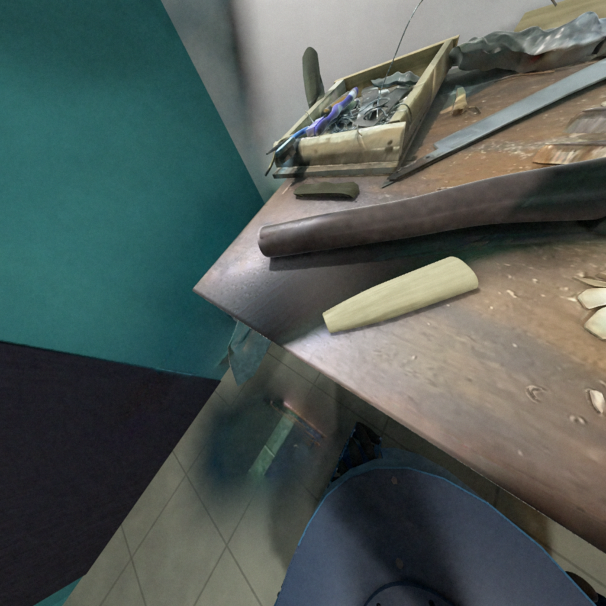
**How far is the wood chip seen at column 592, row 297 from where the picture was taken?**
8.6 cm

**Who's farther from the camera here, the large grey blade seen at column 591, row 71 or the pale wooden stick seen at column 437, row 281?**
the large grey blade

**Estimate the distance that separates pixel column 168, row 471 and the pale wooden stick seen at column 437, row 281.**
123.8 cm

